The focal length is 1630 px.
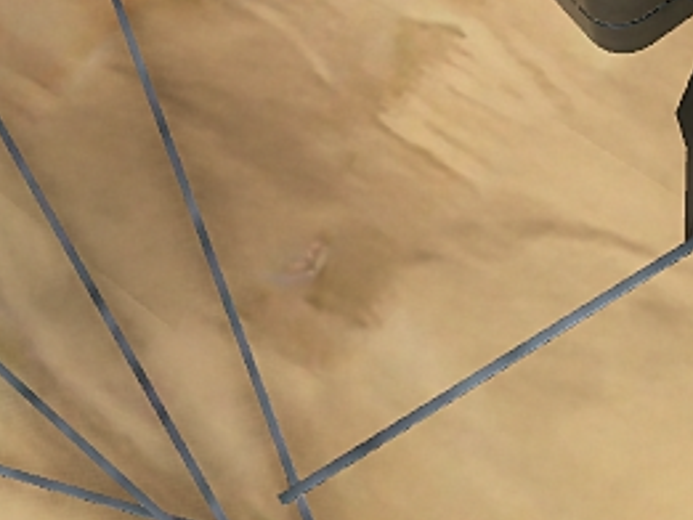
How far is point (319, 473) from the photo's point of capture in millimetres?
320

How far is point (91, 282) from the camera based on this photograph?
1.414ft

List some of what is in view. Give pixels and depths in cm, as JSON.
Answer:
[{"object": "thin metal skewer", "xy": [351, 455], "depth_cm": 32.0}]

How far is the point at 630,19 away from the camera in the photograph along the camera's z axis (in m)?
0.208

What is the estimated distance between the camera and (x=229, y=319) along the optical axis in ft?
1.369
